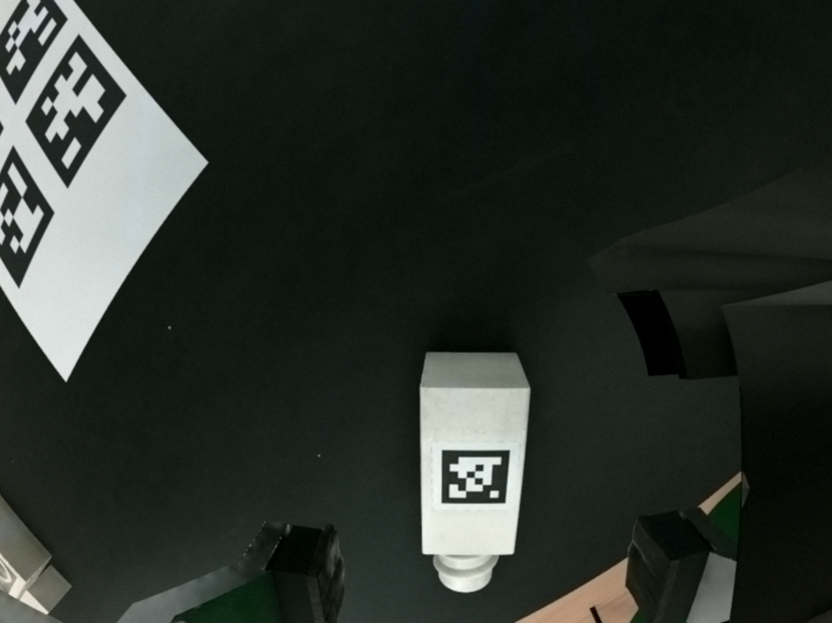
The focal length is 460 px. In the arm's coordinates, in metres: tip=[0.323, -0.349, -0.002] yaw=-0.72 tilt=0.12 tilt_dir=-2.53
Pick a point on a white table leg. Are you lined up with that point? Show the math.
White table leg: pixel (465, 507)
Where the gripper would land: (479, 448)
Offset right in the picture ≈ -0.004 m
Offset up in the picture ≈ -0.022 m
Picture right, in the arm's axes = (cos(yaw), sin(yaw)) = (cos(-0.72), sin(-0.72)) = (0.752, -0.659)
Picture up, in the arm's axes = (-sin(yaw), cos(yaw)) = (0.659, 0.752)
Move = offset right × picture right + offset up × picture up = -0.004 × (0.752, -0.659) + (-0.022) × (0.659, 0.752) = (-0.018, -0.014) m
Goal = tip + move = (0.323, -0.349) + (-0.018, -0.014) = (0.305, -0.363) m
Distance to move = √((-0.018)² + (-0.014)²) = 0.023 m
Lined up (within 0.02 m)? 0.023 ≥ 0.02, so no
